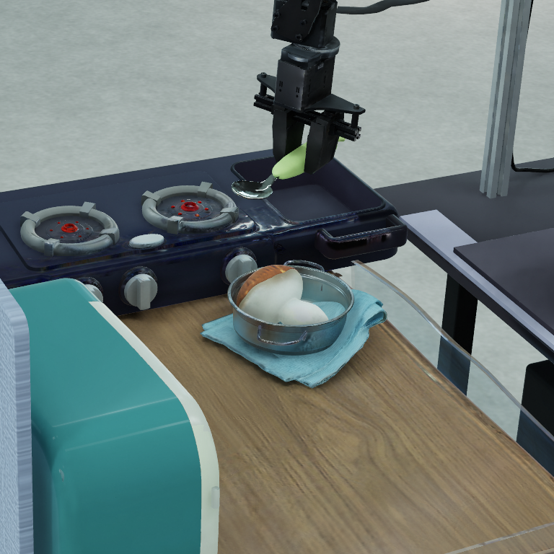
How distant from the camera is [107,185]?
1536mm

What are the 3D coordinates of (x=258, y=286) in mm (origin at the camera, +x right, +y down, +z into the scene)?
(-15, 8, 1387)

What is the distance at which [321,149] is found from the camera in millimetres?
1480

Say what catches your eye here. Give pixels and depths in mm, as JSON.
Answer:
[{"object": "blue cloth", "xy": [289, 368], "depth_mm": 1357}, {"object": "silver metal pot", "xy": [301, 337], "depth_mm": 1344}, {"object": "spoon", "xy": [263, 191], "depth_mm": 1468}]

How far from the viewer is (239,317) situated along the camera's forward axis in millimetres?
1379

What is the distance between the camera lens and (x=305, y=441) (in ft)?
4.205

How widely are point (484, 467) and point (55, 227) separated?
42.1 centimetres

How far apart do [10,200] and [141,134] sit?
6.336 ft

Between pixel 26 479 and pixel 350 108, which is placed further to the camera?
pixel 350 108

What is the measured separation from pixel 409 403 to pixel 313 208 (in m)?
0.312

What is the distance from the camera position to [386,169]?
10.955 ft

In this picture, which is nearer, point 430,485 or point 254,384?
point 430,485

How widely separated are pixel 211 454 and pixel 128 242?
45.2 cm

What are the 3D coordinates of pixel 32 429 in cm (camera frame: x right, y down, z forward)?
(-14.0, 8.7, 100.1)

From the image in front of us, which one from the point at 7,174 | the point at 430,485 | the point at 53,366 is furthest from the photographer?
the point at 7,174

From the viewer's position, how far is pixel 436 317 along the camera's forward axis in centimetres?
284.4

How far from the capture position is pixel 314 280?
143.5 centimetres

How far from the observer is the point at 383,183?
10.775 ft
